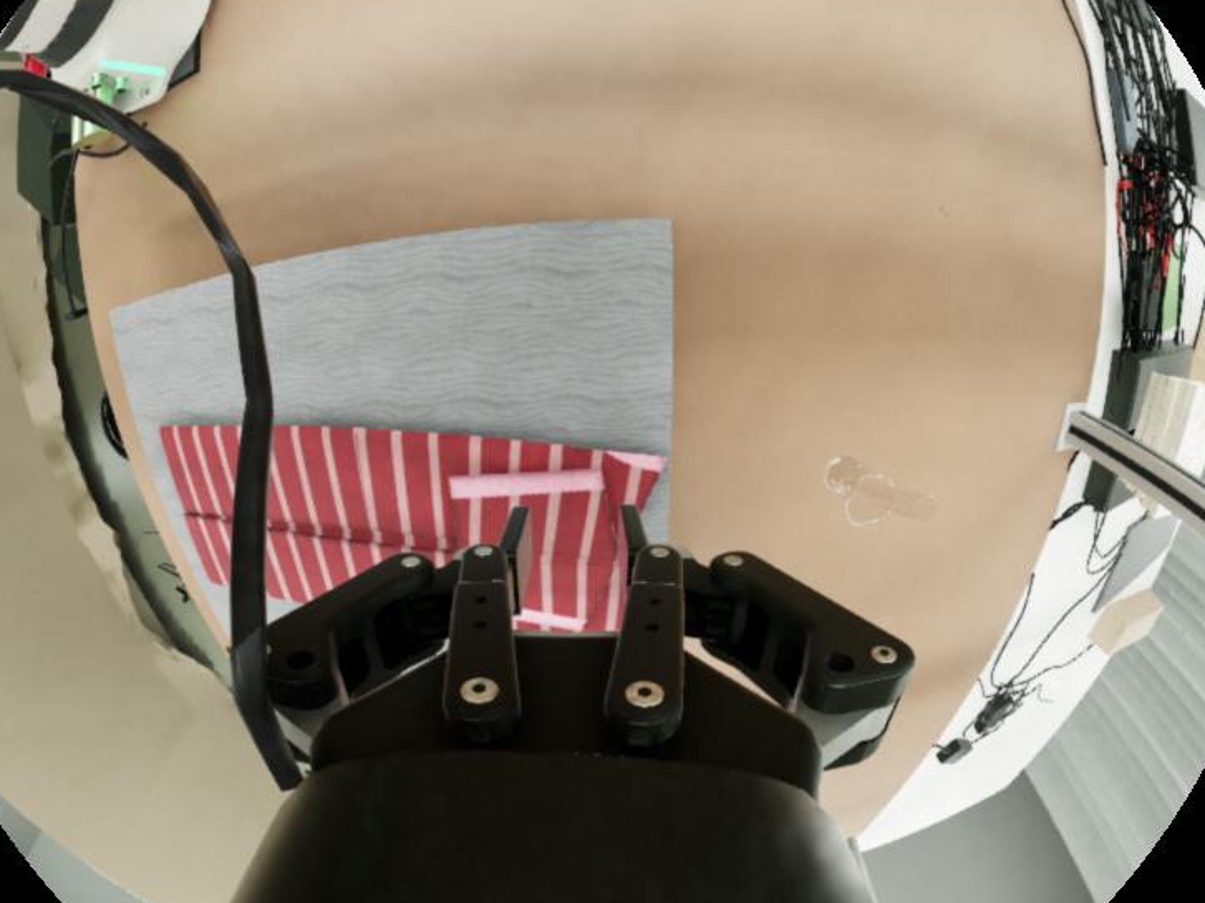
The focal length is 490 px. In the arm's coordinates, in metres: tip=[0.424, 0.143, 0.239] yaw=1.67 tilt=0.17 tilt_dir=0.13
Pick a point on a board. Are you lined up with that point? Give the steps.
Board: pixel (413, 305)
Going straight down, the gripper lands at: (578, 397)
Offset right in the picture ≈ -0.101 m
Offset up in the picture ≈ 0.061 m
Picture right, in the arm's axes = (cos(yaw), sin(yaw)) = (cos(1.67), sin(1.67)) = (-0.099, 0.995)
Picture up, in the arm's axes = (-sin(yaw), cos(yaw)) = (-0.995, -0.099)
Move = offset right × picture right + offset up × picture up = -0.101 × (-0.099, 0.995) + 0.061 × (-0.995, -0.099) = (-0.051, -0.107) m
New position = tip + move = (0.424, 0.143) + (-0.051, -0.107) = (0.373, 0.036) m
Length of the move = √((-0.051)² + (-0.107)²) = 0.119 m
Lined up (within 0.02 m)? 0.119 ≥ 0.02, so no
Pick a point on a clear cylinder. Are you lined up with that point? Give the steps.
Clear cylinder: pixel (889, 499)
Going straight down, the gripper lands at: (578, 397)
Offset right in the picture ≈ 0.223 m
Offset up in the picture ≈ -0.063 m
Picture right, in the arm's axes = (cos(yaw), sin(yaw)) = (cos(1.67), sin(1.67)) = (-0.099, 0.995)
Picture up, in the arm's axes = (-sin(yaw), cos(yaw)) = (-0.995, -0.099)
Move = offset right × picture right + offset up × picture up = 0.223 × (-0.099, 0.995) + (-0.063) × (-0.995, -0.099) = (0.041, 0.228) m
New position = tip + move = (0.424, 0.143) + (0.041, 0.228) = (0.465, 0.371) m
Length of the move = √(0.041² + 0.228²) = 0.232 m
Lined up (within 0.02 m)? 0.232 ≥ 0.02, so no
